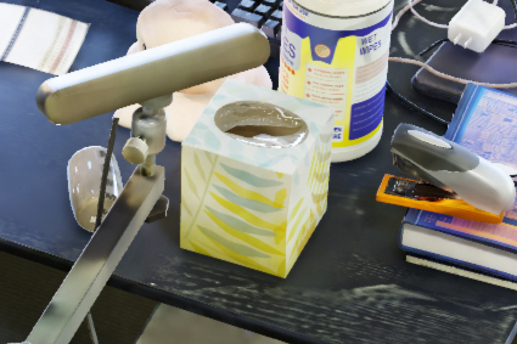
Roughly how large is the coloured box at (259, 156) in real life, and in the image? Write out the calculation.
Physical size: about 16.9 cm
Endpoints: (229, 261), (278, 91)
Size in the image = sqrt((278 - 229)^2 + (261 - 91)^2) = 177 px
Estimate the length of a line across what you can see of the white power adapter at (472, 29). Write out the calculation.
Physical size: about 5.8 cm
Endpoints: (459, 44), (493, 5)
Size in the image = sqrt((493 - 459)^2 + (44 - 5)^2) = 52 px
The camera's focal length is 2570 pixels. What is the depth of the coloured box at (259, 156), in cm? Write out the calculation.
Distance from the camera = focal length * physical size / size in the image = 2570 * 16.9 / 177 = 245.4 cm
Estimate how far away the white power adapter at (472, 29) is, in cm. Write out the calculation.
Distance from the camera = focal length * physical size / size in the image = 2570 * 5.8 / 52 = 286.7 cm
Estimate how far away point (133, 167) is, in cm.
256.3
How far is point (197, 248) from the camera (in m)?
2.466
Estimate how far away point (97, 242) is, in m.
1.872
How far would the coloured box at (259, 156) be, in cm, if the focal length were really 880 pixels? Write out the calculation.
Distance from the camera = focal length * physical size / size in the image = 880 * 16.9 / 177 = 84.0 cm
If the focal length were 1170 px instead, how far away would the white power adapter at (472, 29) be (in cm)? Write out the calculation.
Distance from the camera = focal length * physical size / size in the image = 1170 * 5.8 / 52 = 130.5 cm
